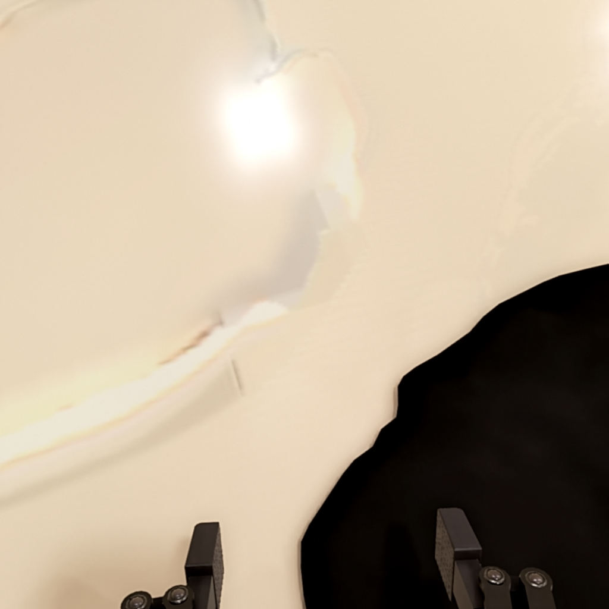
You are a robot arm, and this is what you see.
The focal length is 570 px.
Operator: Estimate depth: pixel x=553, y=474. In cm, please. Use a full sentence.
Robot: In this image, the depth of pixel x=553, y=474 is roughly 21.2 centimetres.
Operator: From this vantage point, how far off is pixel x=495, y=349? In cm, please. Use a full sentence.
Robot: The z-distance from the camera to pixel x=495, y=349 is 23.1 centimetres.
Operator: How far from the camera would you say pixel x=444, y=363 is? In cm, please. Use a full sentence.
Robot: Measured from the camera, pixel x=444, y=363 is 22.9 centimetres away.
